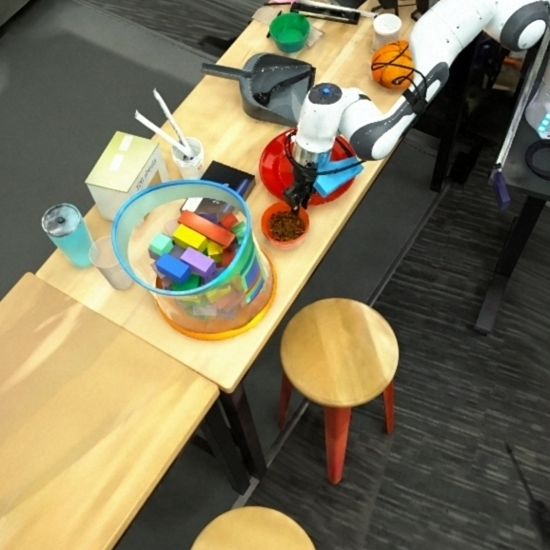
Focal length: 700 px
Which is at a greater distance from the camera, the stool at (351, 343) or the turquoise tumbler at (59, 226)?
The stool.
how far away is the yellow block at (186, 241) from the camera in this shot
1.52 metres, roughly.
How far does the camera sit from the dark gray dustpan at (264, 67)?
Somewhere near 2.05 metres.
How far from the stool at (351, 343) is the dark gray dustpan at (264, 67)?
I'd say 0.84 metres.
